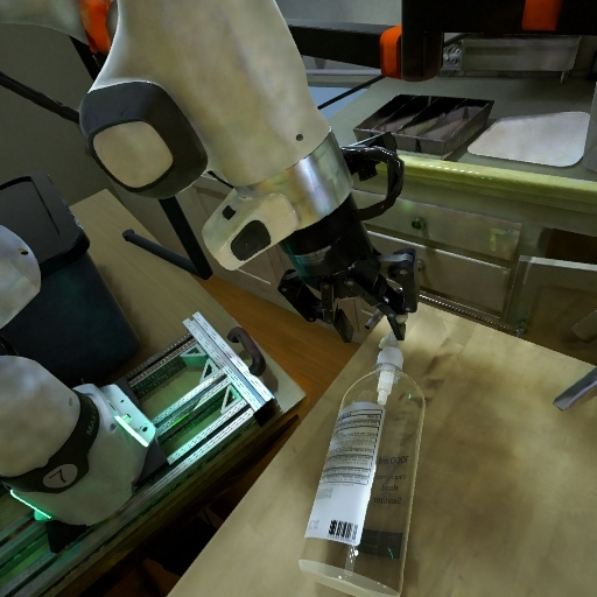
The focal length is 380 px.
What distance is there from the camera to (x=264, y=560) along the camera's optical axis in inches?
14.62

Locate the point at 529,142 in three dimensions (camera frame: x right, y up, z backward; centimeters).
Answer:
(49.6, 33.3, -81.6)

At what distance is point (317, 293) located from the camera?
1563 mm

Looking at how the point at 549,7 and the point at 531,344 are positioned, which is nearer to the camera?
the point at 549,7

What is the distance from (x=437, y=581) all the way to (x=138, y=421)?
0.46 meters

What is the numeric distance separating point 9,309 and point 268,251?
124.1cm

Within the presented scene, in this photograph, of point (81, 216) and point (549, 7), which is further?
point (81, 216)

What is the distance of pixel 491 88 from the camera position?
3.490ft

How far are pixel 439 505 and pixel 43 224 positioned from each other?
29.13 inches

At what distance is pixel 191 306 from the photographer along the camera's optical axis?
2.765ft

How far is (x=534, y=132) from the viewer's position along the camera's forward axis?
84.1 centimetres

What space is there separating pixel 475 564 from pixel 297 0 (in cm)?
163.5

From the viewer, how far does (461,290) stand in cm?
104.1

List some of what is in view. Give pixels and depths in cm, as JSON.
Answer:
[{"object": "white flat slab", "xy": [541, 132], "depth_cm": 83.5}, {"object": "black caddy", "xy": [416, 133], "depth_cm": 94.8}, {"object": "clear pump bottle", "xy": [364, 475], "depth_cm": 32.8}, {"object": "kitchen drawer", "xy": [437, 226], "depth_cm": 94.8}]

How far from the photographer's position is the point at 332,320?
1.324 feet

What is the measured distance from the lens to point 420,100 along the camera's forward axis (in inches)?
39.49

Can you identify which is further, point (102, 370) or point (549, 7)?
point (102, 370)

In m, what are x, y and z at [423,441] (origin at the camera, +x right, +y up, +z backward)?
(0.137, -0.156, -0.416)
